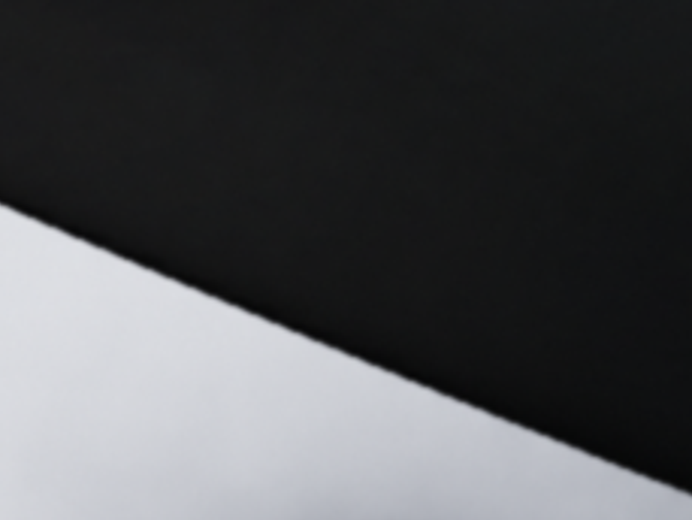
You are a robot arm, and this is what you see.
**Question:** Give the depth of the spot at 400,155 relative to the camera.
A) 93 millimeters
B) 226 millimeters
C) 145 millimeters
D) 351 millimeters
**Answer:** C

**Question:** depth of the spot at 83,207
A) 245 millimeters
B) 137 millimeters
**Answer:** B

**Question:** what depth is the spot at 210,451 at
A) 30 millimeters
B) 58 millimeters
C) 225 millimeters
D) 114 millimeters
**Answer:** D

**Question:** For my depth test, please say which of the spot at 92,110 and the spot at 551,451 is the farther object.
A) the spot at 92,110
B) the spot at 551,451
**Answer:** A

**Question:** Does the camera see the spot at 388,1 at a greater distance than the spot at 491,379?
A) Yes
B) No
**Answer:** A

